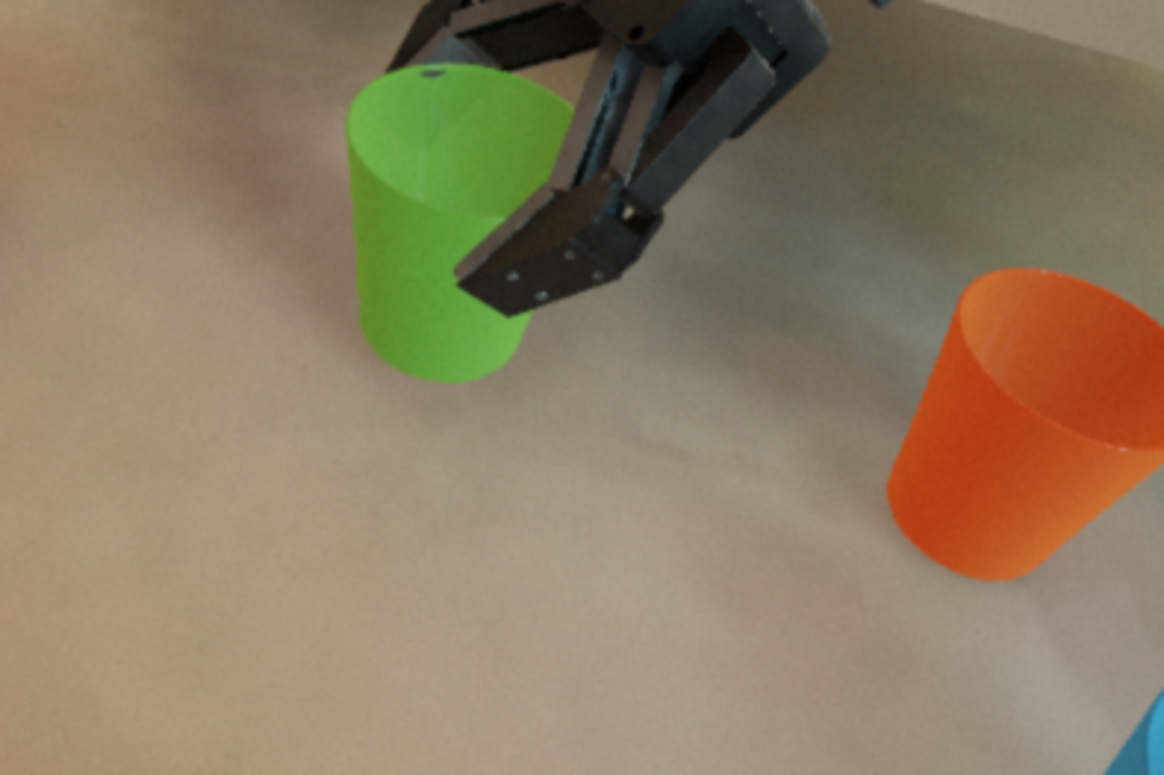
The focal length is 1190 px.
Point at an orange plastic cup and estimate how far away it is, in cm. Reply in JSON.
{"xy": [976, 458], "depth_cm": 36.5}
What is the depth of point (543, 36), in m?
0.374
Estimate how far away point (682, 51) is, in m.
0.317
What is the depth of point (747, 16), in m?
0.320
